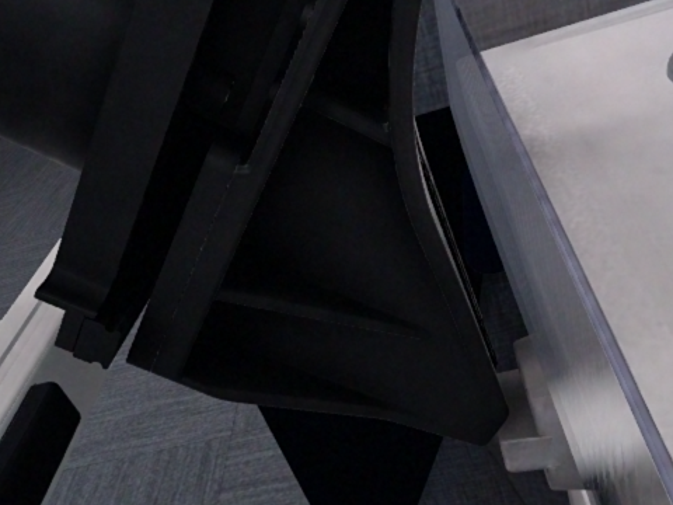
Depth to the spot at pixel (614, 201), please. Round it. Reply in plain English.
The spot at pixel (614, 201) is at a depth of 13 centimeters.
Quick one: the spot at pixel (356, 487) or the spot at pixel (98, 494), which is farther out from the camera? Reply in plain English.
Of the spot at pixel (98, 494) and the spot at pixel (356, 487), the more distant from the viewpoint is the spot at pixel (98, 494).
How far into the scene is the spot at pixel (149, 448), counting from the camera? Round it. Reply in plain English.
The camera sees the spot at pixel (149, 448) at a depth of 111 centimeters.
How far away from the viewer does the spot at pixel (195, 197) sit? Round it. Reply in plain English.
The distance from the camera to the spot at pixel (195, 197) is 12 centimeters.
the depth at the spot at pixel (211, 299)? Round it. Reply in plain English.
In camera coordinates, the spot at pixel (211, 299) has a depth of 13 centimeters.
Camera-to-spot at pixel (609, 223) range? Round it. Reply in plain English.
The photo places the spot at pixel (609, 223) at a depth of 13 centimeters.
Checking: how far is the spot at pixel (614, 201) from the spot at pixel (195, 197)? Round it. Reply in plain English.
Taking depth into account, the spot at pixel (614, 201) and the spot at pixel (195, 197) are 8 centimeters apart.
